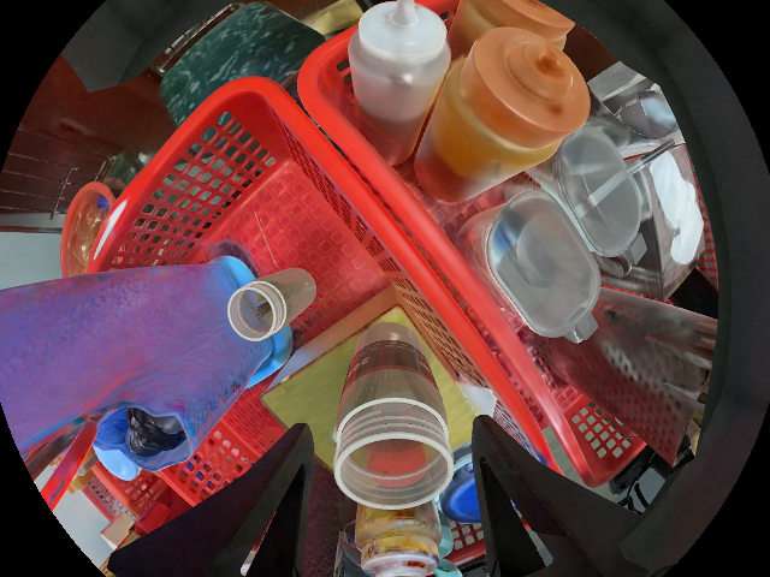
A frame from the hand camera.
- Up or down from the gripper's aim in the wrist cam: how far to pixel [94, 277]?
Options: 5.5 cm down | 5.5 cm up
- 5.5 cm up
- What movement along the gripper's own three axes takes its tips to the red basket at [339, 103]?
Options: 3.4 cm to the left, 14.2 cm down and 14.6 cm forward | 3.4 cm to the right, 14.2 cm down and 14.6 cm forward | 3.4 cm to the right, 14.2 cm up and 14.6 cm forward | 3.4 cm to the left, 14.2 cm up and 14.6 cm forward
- 3.4 cm to the left, 14.2 cm up and 14.6 cm forward
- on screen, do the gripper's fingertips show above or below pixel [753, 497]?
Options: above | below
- above
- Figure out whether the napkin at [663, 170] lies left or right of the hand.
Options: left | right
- right
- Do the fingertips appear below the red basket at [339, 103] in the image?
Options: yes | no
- yes
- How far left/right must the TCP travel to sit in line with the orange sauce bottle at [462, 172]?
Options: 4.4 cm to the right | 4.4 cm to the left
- 4.4 cm to the right
